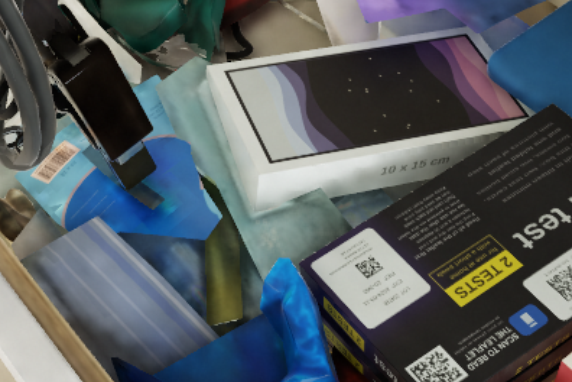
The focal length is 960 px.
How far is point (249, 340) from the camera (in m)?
0.51
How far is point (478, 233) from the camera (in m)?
0.49
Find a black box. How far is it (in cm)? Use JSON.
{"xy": [481, 285], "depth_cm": 47.4}
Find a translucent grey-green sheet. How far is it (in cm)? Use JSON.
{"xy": [202, 122], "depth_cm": 56.4}
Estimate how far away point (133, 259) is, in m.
0.53
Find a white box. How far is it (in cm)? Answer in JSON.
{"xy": [314, 116], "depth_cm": 54.5}
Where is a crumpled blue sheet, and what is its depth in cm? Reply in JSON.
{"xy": [286, 345], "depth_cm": 48.2}
